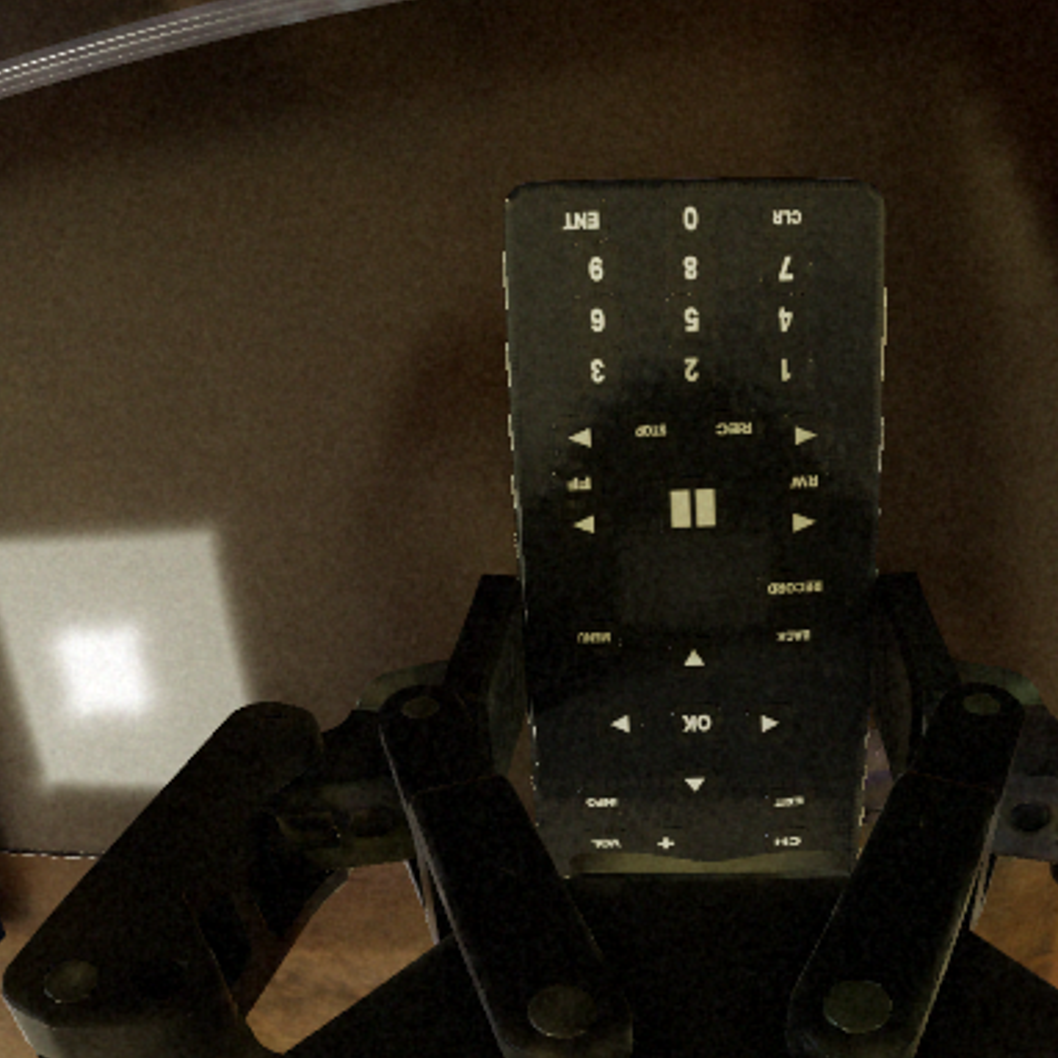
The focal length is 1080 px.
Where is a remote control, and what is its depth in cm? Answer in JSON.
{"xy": [703, 719], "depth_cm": 16.9}
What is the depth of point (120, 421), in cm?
24.9
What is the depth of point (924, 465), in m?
0.25
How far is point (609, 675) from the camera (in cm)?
16.8
